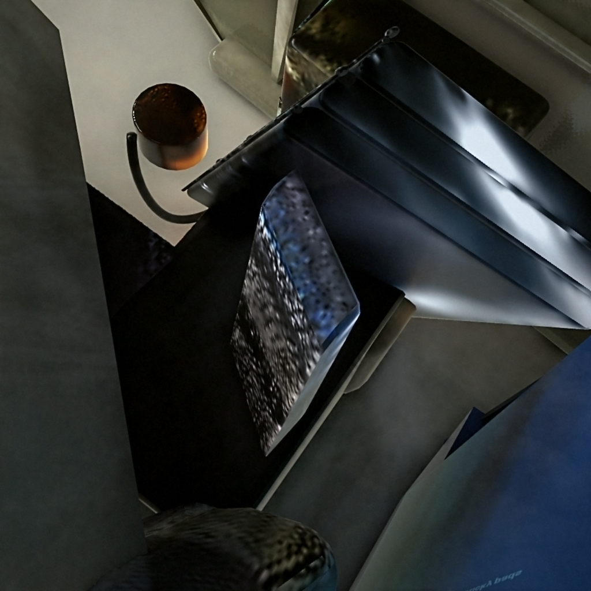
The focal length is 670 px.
(1) From where this photo was taken, how far away is pixel (228, 119)? Roughly is fine.
Solution: Depth: 10 inches.
(2) How far does pixel (459, 523) lie from the point of view of this shot? Roughly is fine.
Solution: It's about 5 inches away.
(3) Can you tell me whether pixel (179, 337) or pixel (23, 365) is closer to the camera?
Solution: Pixel (23, 365).
(4) Along the viewing direction, how far away is pixel (148, 529)? Roughly is fine.
Solution: Pixel (148, 529) sits about 5 inches away.
(5) Which sits further from the lens, pixel (436, 233) or pixel (428, 30)?
Solution: It would be pixel (428, 30).
